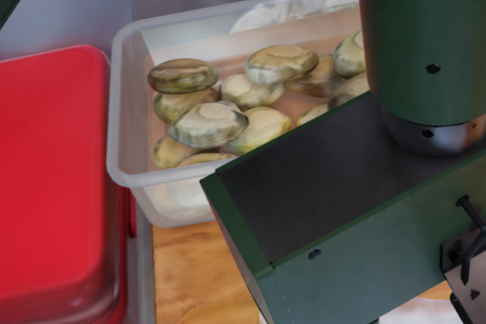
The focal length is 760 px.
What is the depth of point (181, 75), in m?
0.593
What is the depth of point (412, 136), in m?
0.228
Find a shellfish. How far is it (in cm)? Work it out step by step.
Position in the image: (201, 124)
Opposite edges: (167, 132), (249, 118)
Size in pixels = sqrt((249 - 167)^2 + (132 - 118)^2) = 83 px
Real size: about 6.3 cm
Distance from the camera = focal length * real size / size in pixels = 760 * 6.3 / 83 = 57.7 cm
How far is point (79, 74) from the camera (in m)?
1.241
